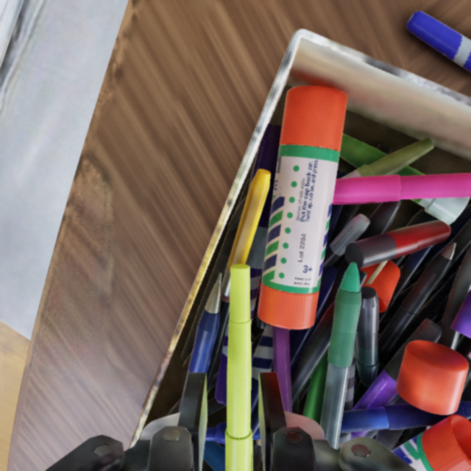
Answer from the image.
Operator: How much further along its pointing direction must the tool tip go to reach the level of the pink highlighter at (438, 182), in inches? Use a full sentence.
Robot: Moving straight along its axis, the tool tip reaches the level of the pink highlighter at (438, 182) after 1.1in.
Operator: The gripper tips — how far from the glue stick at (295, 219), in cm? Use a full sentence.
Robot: From the fingertips, the distance to the glue stick at (295, 219) comes to 7.6cm.
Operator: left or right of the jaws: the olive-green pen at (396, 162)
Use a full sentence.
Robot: Compared with the jaws, the olive-green pen at (396, 162) is off to the right.
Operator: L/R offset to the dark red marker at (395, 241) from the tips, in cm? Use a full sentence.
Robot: For the fingers to line up with the dark red marker at (395, 241), the hand should shift 7.4cm to the right.
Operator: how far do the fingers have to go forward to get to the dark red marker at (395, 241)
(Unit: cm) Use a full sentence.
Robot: Projected onto the approach axis, the distance from the fingertips to the dark red marker at (395, 241) comes to 3.2cm.
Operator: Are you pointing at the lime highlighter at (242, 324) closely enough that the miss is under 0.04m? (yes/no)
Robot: yes
